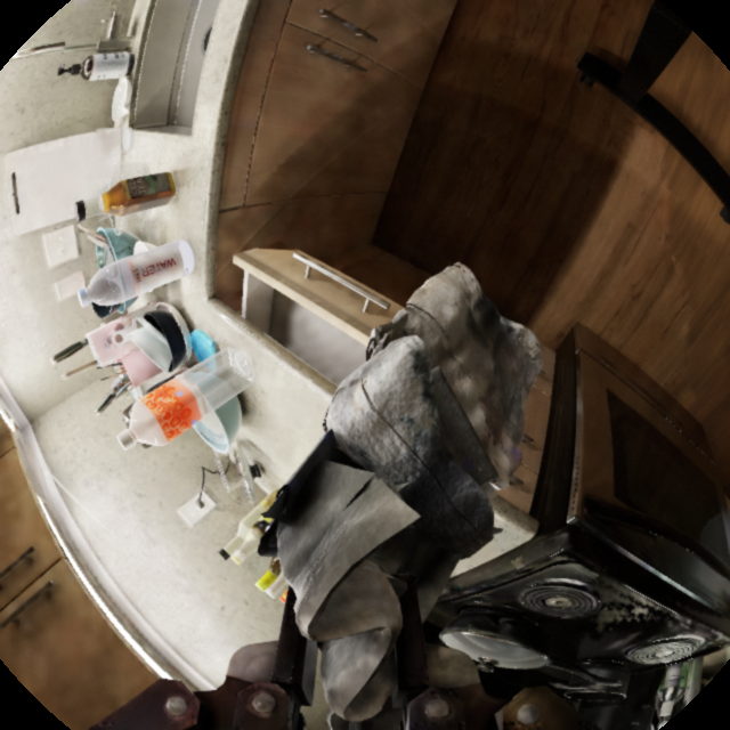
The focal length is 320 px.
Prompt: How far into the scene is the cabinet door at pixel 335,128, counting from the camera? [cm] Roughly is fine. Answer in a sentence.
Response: The depth is 65 cm.

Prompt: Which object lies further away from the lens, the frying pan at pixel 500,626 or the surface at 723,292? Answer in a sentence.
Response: I'd go with the surface at 723,292.

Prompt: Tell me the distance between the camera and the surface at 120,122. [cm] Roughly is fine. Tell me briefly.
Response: Around 54 cm.

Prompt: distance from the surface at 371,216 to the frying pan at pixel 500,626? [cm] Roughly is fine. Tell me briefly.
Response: About 124 cm, straight-line.

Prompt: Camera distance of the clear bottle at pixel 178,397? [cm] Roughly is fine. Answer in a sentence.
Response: Its depth is about 50 cm.

